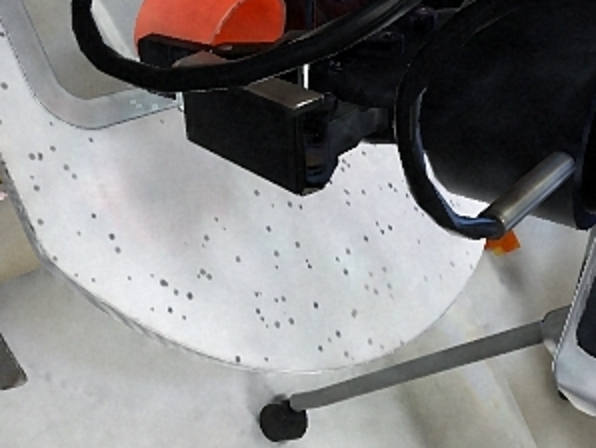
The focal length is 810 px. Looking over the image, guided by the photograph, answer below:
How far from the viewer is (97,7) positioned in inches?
18.24

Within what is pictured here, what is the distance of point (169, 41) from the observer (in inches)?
11.87

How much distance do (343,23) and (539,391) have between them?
1476 mm

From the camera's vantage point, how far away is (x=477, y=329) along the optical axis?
1449 mm

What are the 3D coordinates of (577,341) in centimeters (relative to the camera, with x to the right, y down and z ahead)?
(6.8, 2.9, 21.3)

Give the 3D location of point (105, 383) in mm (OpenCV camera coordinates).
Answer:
(-229, 189, 939)

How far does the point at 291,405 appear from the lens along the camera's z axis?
1049mm

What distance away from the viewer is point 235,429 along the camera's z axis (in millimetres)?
1047

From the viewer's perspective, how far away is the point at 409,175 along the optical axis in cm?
16.4

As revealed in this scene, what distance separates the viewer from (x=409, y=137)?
158 millimetres

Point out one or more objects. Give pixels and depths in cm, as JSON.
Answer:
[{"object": "red cup", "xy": [255, 17], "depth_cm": 34.5}]

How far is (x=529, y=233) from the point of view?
1650mm
